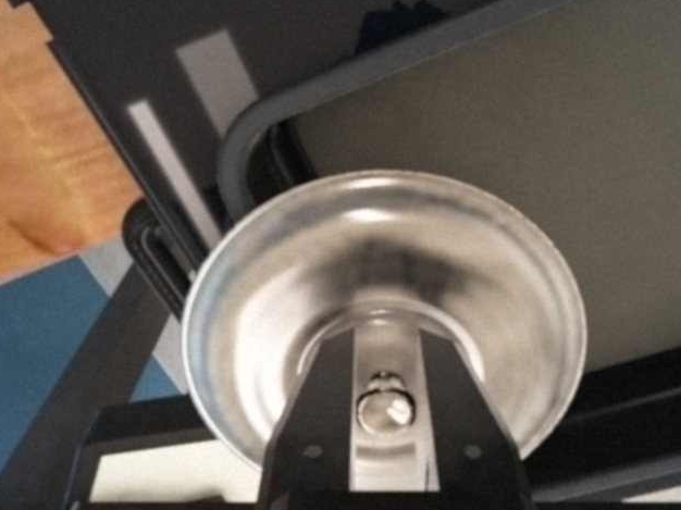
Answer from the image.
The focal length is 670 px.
(1) Checking: how far is the point at (86, 102) from my camera right now? Report lengths in inches.
Solution: 6.0 inches
(2) What's the z-distance of the point at (210, 137) from the camera? Report lengths in inches.
Solution: 6.1 inches
(3) depth check: the point at (474, 509) vs the point at (34, 316), which is farther
Solution: the point at (34, 316)
(4) Find the depth of the point at (136, 79). Report lengths in inches.
Solution: 5.9 inches
(5) The point at (418, 11) is how far from the camera? Report lengths in inches.
Solution: 5.4 inches
(6) What distance separates the point at (346, 202) from the camera? Report lengths in inches.
Solution: 5.4 inches
(7) How far is it from the point at (86, 102) over to the point at (210, 137)? Report lengths in inches.
Solution: 1.1 inches
